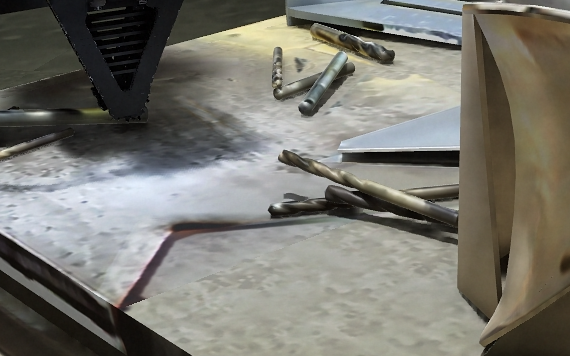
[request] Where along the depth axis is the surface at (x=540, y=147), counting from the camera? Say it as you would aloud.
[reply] Seventeen inches.
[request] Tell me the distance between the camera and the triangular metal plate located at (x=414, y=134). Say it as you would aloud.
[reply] Twenty-six inches.
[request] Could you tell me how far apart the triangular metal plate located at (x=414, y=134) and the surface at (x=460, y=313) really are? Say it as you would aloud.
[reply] Seven inches.
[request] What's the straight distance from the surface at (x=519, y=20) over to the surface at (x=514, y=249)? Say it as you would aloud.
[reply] Four inches.
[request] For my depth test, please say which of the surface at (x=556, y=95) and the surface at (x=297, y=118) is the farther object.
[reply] The surface at (x=297, y=118).
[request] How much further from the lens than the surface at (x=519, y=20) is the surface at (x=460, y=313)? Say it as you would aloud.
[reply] Four inches.
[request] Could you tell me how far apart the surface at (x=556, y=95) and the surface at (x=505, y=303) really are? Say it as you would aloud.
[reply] Three inches.
